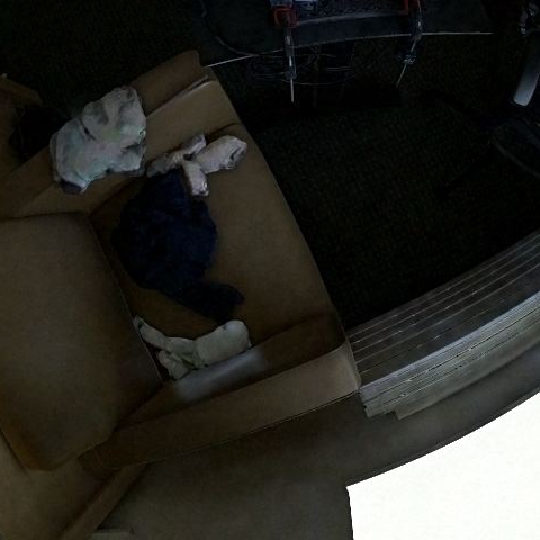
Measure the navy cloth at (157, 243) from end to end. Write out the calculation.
Real size ~ 26.9 cm
Opposite edges: (126, 271), (205, 201)
Apparent size = sqrt((205 - 126)**2 + (271 - 201)**2) = 106 px
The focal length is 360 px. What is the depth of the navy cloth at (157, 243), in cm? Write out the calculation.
Depth = focal length * real size / apparent size = 360 * 26.9 / 106 = 91.4 cm
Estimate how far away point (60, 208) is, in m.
0.889
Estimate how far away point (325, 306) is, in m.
0.884
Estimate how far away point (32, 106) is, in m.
1.201
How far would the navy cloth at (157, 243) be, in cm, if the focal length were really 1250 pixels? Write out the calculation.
Depth = focal length * real size / apparent size = 1250 * 26.9 / 106 = 317.2 cm
